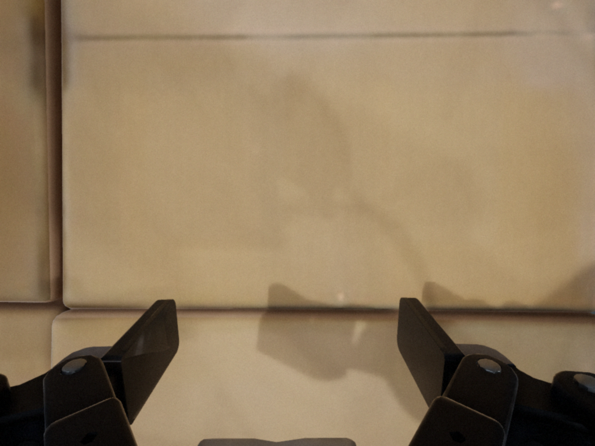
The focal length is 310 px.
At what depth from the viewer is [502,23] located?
0.180 m

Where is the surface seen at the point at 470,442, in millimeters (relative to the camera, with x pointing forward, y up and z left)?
(49, -35, -28)

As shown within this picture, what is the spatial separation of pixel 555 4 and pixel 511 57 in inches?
1.56

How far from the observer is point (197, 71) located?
182 mm

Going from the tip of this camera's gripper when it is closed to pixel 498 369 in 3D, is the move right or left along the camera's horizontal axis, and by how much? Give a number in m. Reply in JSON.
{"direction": "right", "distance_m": 0.051}

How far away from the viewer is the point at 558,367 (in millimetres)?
181

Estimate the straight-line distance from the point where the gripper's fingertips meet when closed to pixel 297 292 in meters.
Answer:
0.055

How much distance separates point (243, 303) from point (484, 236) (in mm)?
152

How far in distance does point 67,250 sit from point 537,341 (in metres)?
0.286

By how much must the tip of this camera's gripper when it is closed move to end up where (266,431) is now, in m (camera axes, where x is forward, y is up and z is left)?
(0.050, -0.089, 0.014)

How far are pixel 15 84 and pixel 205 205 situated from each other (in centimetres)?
13.1

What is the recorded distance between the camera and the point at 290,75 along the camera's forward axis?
182 millimetres

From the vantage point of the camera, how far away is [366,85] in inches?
7.16

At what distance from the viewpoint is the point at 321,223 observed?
7.29 inches

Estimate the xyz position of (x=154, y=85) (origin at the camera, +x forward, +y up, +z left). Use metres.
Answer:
(0.182, 0.082, 0.085)

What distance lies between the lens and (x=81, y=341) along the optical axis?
7.09 inches

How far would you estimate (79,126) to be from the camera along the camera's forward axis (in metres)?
0.183

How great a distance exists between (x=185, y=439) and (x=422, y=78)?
0.841 ft

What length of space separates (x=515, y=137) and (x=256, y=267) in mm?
173

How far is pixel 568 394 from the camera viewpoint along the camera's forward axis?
6.5cm

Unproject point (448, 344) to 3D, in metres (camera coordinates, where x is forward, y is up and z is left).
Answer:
(0.086, -0.034, -0.042)

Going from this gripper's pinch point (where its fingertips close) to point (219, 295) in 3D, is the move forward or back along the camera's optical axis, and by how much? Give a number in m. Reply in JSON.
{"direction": "forward", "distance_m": 0.055}
